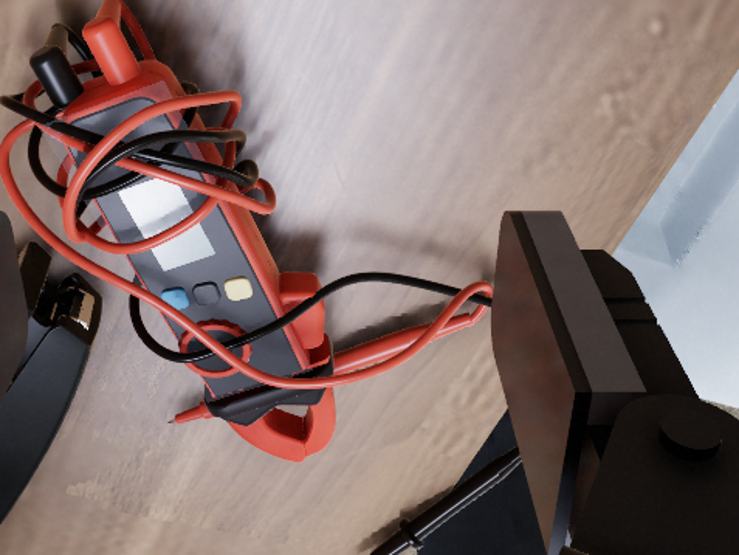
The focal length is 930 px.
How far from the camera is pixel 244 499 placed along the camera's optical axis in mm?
417

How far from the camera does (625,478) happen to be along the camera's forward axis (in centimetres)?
7.8

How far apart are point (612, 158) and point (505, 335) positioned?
0.231 metres

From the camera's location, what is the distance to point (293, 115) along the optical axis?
321 millimetres

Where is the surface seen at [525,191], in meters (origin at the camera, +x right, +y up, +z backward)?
(0.056, 0.032, -0.340)

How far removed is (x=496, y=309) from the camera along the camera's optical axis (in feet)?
0.411

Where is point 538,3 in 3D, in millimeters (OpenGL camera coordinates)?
(55, 90, -303)

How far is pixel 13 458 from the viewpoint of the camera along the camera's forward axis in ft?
1.183

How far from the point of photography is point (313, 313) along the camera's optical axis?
0.322 metres

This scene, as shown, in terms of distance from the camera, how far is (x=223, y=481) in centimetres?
41.1

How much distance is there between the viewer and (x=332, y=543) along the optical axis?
0.433 m

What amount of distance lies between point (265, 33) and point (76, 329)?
0.125 metres

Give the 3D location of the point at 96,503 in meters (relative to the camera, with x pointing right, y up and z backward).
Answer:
(-0.121, -0.099, -0.416)

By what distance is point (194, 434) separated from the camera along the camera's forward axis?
0.397m
